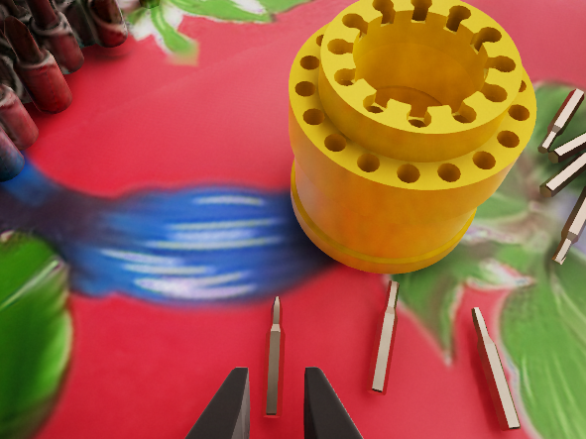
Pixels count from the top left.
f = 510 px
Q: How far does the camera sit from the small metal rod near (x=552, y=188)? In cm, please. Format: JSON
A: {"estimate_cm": 13.7}
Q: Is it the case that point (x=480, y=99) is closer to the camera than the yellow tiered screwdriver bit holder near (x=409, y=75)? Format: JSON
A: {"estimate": true}
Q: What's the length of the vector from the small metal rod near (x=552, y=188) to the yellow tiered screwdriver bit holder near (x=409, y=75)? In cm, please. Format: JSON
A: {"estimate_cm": 5.3}
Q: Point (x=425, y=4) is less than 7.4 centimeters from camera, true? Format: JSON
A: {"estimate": false}
